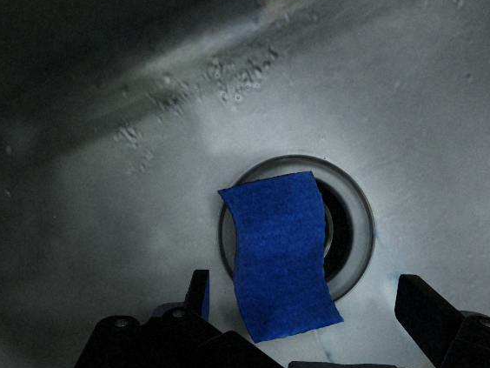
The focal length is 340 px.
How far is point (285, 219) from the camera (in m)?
0.241
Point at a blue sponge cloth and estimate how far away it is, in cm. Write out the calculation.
Pixel: (276, 204)
Edges: (266, 178), (294, 334)
Size in pixels = sqrt((294 - 266)**2 + (334 - 178)**2) = 158 px
Actual size ~ 11.2 cm
Depth = focal length * actual size / size in pixels = 340 * 11.2 / 158 = 24.1 cm
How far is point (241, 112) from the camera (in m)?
0.257
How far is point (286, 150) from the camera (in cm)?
26.1
